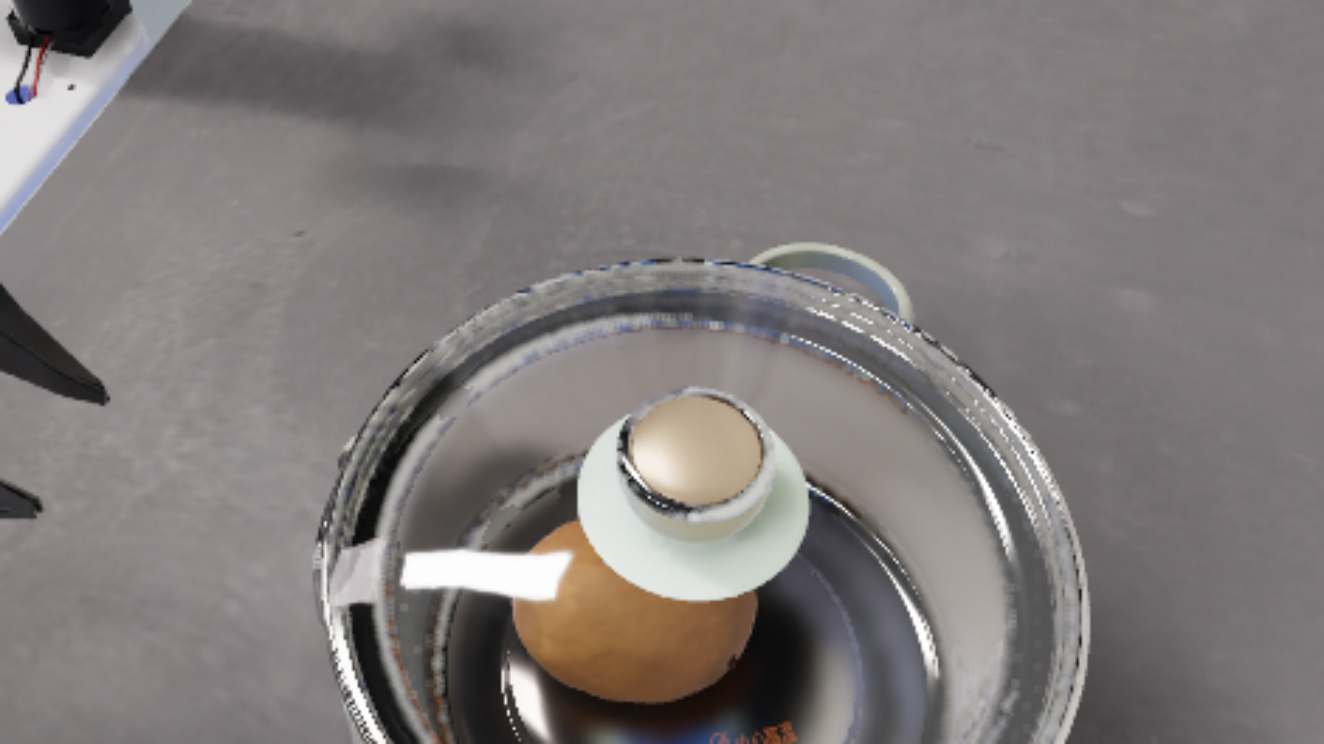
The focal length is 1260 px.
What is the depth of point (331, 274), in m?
0.677
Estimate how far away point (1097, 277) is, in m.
0.632
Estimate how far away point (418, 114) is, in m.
0.756
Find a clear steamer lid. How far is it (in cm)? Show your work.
Location: (815, 562)
Endpoints: (321, 603), (1087, 603)
Size in pixels = 1087 - 321 = 766 px
Physical size ≈ 23.2 cm
Distance from the camera = focal length * physical size / size in pixels = 1260 * 23.2 / 766 = 38.2 cm
